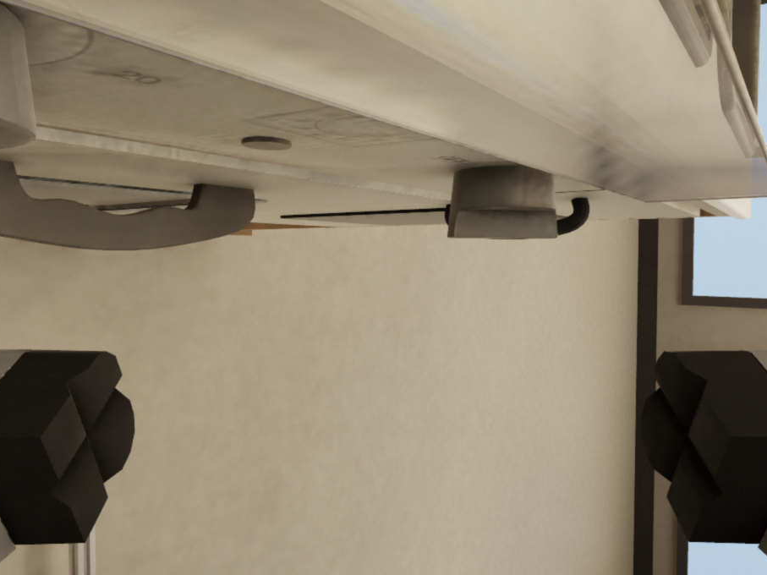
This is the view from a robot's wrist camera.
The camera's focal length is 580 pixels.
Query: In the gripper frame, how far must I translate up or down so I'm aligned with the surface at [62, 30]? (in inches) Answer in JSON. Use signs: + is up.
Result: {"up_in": 1.7}
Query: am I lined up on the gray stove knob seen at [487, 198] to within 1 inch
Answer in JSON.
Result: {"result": false}
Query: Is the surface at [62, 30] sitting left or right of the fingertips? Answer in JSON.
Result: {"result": "left"}
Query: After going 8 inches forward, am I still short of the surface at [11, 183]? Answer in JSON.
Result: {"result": false}
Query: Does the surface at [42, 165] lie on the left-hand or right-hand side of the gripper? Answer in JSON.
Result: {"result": "left"}
